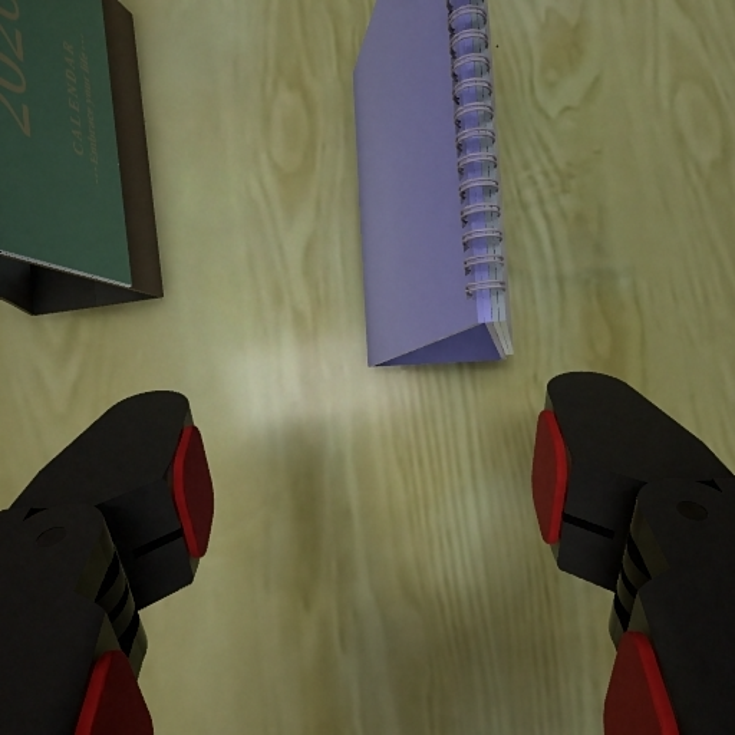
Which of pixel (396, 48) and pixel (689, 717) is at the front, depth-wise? Of pixel (396, 48) and pixel (689, 717), nearest the camera position is pixel (689, 717).
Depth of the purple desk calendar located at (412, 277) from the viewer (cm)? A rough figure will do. By my estimate, the purple desk calendar located at (412, 277) is 25 cm from the camera.
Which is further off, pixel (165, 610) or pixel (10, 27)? Of the pair pixel (165, 610) and pixel (10, 27), the one farther out is pixel (165, 610).
